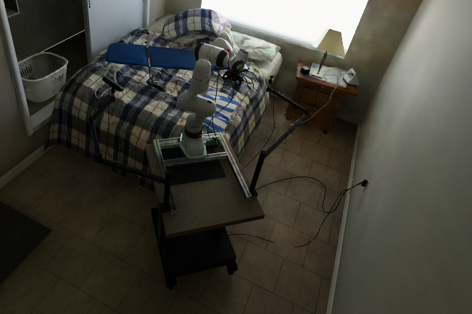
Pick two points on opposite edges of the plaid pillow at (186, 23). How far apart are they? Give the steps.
Actual span ≈ 69.4 cm
Edge pixels: (164, 25), (228, 21)
Span in pixels = √((228 - 164)² + (25 - 21)²) = 64 px
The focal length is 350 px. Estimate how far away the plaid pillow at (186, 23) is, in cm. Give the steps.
Distance = focal length × actual span / span in pixels = 350 × 69.4 / 64 = 379.5 cm
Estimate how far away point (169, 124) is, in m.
2.703
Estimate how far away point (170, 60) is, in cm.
338.8
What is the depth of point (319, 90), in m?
3.655
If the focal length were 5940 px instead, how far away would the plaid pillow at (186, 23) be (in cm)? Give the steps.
Distance = focal length × actual span / span in pixels = 5940 × 69.4 / 64 = 6441.2 cm
